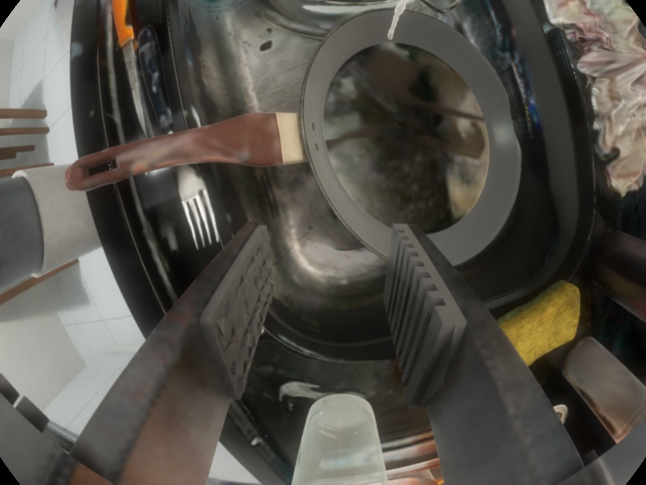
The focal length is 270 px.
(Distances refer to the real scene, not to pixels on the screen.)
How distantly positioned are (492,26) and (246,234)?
1.212ft

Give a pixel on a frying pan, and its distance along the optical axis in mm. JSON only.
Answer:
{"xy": [433, 120], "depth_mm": 253}

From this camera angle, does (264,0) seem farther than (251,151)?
Yes

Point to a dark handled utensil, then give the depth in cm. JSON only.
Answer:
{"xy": [156, 85], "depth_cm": 13.7}

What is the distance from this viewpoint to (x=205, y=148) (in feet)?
0.490

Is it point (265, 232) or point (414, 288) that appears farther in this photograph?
point (265, 232)

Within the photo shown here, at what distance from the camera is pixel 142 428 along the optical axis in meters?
0.019

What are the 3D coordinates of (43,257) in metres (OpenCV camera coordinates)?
(-0.423, 0.022, 0.245)

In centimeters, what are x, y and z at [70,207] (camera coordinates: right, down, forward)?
(-39.2, -5.4, 28.2)

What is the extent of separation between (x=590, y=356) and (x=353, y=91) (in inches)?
14.50

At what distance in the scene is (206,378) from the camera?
0.036 metres

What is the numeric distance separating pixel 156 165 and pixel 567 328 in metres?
0.344

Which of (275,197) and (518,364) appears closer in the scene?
(518,364)

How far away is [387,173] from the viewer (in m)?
0.249

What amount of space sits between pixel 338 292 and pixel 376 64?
26.8cm

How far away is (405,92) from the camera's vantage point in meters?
0.239

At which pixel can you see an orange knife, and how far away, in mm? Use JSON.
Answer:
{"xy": [129, 56], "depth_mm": 132}

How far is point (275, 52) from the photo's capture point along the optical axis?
0.271m

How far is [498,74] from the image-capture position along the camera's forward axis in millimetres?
238

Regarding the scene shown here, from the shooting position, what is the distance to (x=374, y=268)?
1.115 feet
